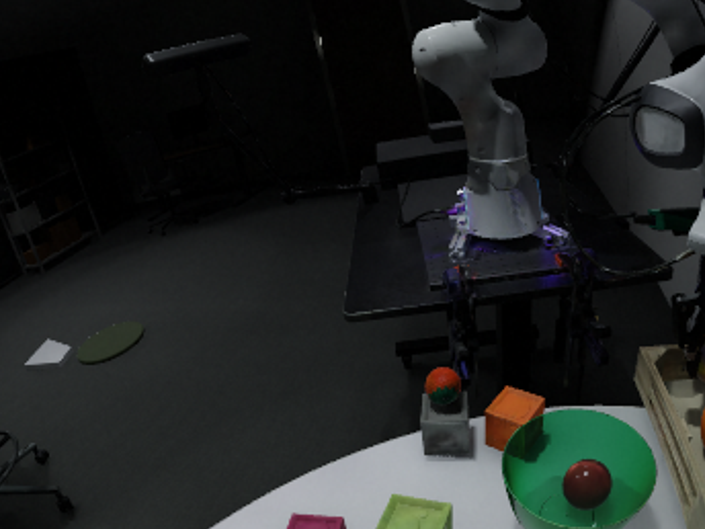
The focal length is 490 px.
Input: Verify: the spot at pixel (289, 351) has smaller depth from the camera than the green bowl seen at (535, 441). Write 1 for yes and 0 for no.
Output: 0
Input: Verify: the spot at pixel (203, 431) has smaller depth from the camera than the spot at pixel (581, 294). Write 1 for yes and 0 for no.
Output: 0
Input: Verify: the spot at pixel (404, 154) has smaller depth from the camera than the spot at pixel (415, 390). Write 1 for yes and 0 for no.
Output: 1
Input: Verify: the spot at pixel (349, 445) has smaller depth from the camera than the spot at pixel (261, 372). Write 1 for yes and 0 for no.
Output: 1
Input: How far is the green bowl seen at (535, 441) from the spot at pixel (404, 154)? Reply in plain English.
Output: About 1.13 metres, straight-line.
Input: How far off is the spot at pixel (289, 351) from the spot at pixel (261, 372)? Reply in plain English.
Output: Best guess: 0.18 metres.
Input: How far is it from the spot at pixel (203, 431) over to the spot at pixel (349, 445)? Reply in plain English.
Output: Estimated: 0.61 metres.
